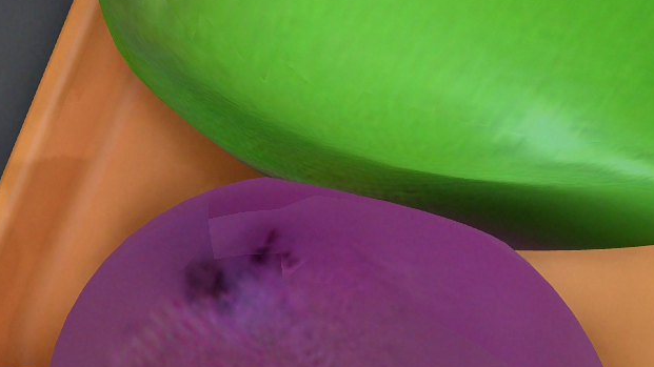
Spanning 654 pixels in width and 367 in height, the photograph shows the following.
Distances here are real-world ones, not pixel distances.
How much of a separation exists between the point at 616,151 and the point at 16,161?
0.090 metres

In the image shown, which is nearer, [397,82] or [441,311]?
[397,82]

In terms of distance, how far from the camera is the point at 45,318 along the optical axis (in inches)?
5.72

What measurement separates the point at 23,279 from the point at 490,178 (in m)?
0.088

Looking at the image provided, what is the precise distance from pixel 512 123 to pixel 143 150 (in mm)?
83

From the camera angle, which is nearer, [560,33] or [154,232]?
[560,33]

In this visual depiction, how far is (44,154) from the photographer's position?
5.23 inches

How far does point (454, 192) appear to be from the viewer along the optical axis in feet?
0.330

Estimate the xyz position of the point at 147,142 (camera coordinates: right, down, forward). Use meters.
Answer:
(-0.029, -0.007, 0.141)

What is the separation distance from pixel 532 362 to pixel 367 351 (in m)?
0.021

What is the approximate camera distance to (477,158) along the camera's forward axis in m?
0.078

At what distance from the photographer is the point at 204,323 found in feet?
0.296

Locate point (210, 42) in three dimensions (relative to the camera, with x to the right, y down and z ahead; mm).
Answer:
(-10, -12, 73)

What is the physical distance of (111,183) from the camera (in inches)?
5.60

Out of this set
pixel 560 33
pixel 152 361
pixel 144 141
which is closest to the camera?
pixel 560 33

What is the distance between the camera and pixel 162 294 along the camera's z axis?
0.305 ft

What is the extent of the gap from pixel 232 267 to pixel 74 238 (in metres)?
0.059

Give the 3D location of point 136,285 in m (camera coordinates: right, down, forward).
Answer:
(-0.021, 0.011, 0.095)

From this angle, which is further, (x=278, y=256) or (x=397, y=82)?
(x=278, y=256)

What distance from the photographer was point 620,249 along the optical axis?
0.142 m

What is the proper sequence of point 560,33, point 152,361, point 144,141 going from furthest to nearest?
point 144,141 → point 152,361 → point 560,33

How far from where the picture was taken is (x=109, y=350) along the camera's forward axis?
0.092 meters

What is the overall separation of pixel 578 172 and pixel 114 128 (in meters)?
0.083
